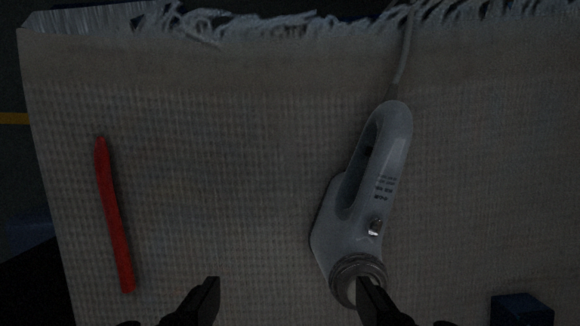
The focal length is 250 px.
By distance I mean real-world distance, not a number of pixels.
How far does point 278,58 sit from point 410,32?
14.6cm

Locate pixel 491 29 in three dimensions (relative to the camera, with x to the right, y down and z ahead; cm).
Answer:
(23.0, -15.3, 28.4)

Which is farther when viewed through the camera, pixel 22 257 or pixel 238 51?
pixel 22 257

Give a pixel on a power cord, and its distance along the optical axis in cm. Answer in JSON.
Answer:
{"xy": [406, 38], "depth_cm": 26.5}

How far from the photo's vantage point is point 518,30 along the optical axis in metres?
0.284

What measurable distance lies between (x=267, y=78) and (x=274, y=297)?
0.286 metres

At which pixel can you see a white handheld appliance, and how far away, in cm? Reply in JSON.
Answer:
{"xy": [349, 228], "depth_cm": 24.1}

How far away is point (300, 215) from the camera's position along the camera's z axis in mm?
318

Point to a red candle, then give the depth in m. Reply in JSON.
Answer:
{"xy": [101, 176], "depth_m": 0.289}

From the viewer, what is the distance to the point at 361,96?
0.965 ft

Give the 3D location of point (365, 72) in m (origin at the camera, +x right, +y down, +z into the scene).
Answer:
(0.089, -0.105, 0.289)

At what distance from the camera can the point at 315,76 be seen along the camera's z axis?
289 millimetres

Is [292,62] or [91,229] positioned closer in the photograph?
[292,62]

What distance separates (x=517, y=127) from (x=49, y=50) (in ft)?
1.824

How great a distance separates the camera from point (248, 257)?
0.326 m

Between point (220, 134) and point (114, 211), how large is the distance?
158 mm

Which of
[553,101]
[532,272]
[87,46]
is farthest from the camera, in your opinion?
[532,272]

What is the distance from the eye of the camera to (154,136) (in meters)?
0.297

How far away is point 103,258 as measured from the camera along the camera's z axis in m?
0.322

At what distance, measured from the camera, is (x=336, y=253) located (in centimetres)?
24.2
